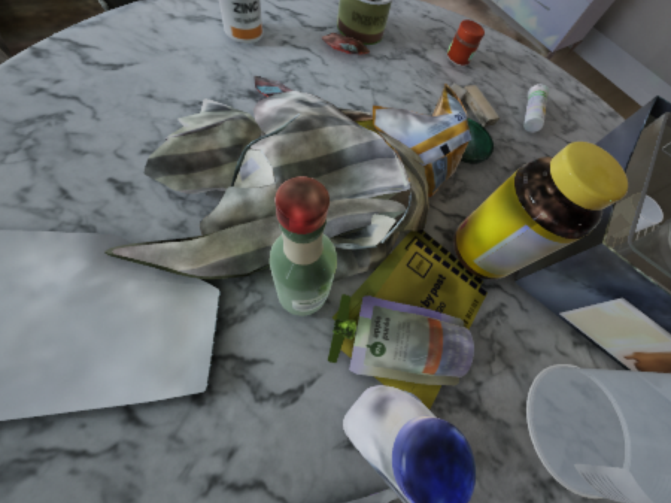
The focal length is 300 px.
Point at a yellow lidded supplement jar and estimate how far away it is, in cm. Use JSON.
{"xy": [492, 233], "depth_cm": 29.2}
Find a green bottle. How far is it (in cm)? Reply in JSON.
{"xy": [313, 263], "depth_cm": 19.5}
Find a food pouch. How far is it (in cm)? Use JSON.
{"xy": [425, 350], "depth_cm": 27.2}
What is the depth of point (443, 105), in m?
0.356
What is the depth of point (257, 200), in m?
0.272
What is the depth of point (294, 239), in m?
0.154
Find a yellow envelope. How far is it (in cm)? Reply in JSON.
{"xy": [439, 284], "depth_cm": 33.6}
